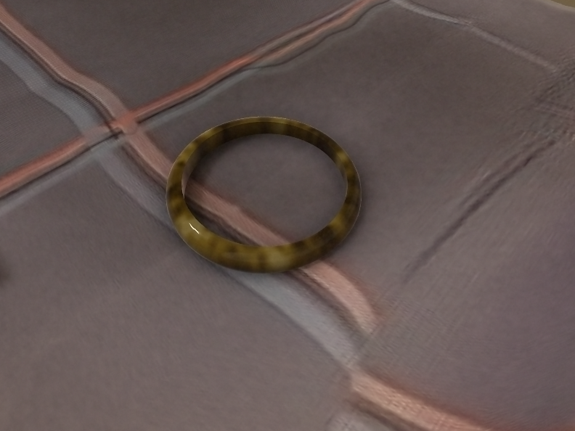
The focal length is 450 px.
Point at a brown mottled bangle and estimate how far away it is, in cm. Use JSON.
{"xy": [237, 254], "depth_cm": 12.9}
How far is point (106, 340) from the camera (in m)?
0.12
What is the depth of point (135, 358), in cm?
11.4
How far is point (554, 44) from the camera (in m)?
0.24
